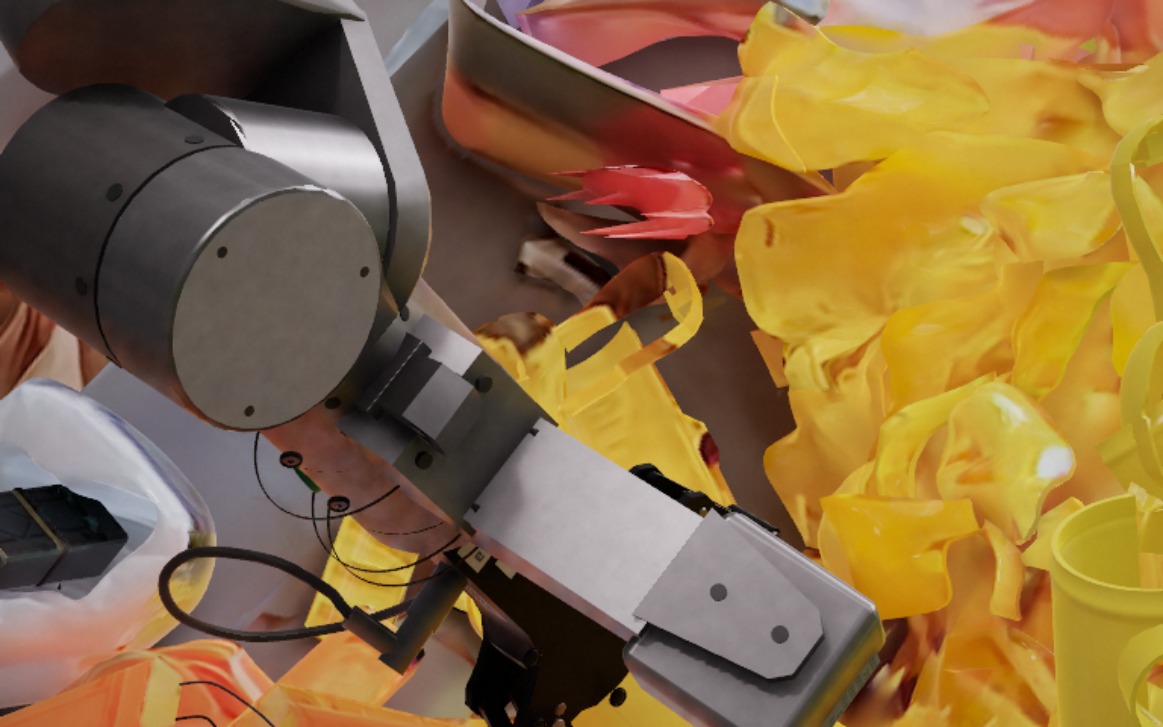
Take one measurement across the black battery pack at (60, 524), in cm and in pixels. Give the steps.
Actual size ≈ 3.8 cm
Edge pixels: (57, 484), (65, 581)
Size in pixels = sqrt((65 - 57)^2 + (581 - 484)^2) = 97 px
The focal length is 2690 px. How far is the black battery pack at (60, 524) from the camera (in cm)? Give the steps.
Depth = focal length * actual size / size in pixels = 2690 * 3.8 / 97 = 105.4 cm
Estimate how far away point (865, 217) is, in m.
1.15
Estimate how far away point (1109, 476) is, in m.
1.03
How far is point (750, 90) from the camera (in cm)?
116.7
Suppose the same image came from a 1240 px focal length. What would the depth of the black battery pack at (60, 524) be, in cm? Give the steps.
Depth = focal length * actual size / size in pixels = 1240 * 3.8 / 97 = 48.6 cm
